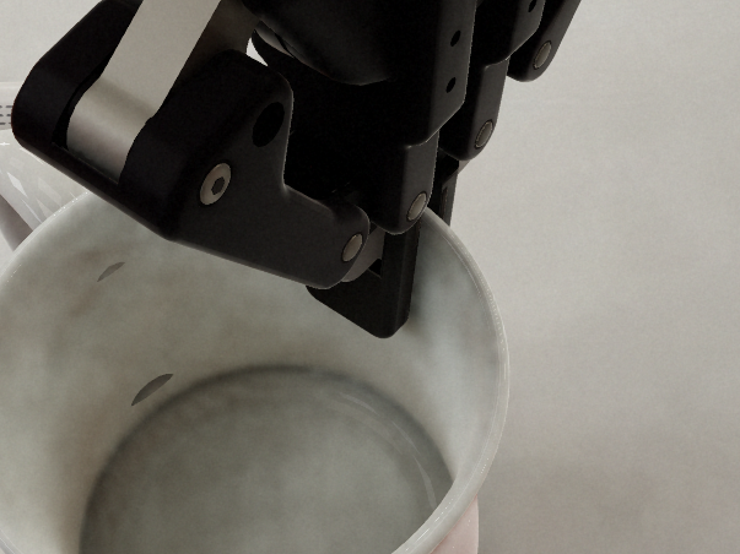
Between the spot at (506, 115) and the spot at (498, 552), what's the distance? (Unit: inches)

5.5in.

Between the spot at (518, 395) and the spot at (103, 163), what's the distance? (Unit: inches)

7.4in.

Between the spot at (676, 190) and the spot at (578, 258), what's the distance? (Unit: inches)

1.4in.

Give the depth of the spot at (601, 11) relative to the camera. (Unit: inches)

15.0in.

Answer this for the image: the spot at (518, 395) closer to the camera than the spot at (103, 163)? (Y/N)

N.

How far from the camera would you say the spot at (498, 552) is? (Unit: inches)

11.2in.

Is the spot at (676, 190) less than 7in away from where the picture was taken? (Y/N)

N.

